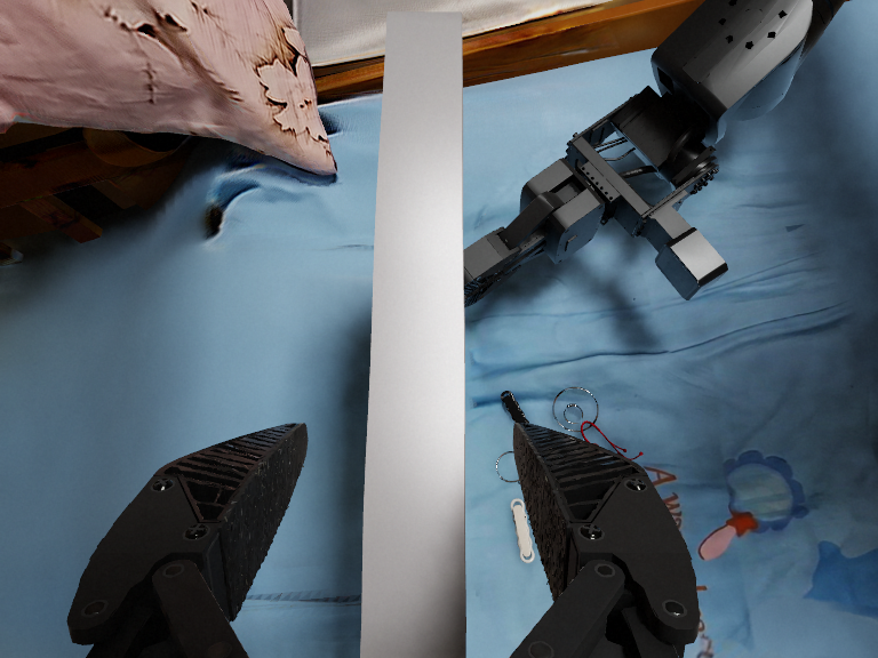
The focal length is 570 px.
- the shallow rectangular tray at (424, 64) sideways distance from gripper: right by 0.3 cm
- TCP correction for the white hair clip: right by 8.8 cm and down by 25.2 cm
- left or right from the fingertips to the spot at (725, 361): right
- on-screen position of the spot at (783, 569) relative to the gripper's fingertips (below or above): below
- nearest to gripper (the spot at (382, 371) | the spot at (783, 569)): the spot at (382, 371)
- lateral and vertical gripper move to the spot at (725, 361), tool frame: right by 28.4 cm and down by 9.6 cm
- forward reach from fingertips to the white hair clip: 26.8 cm
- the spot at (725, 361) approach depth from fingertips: 32.8 cm
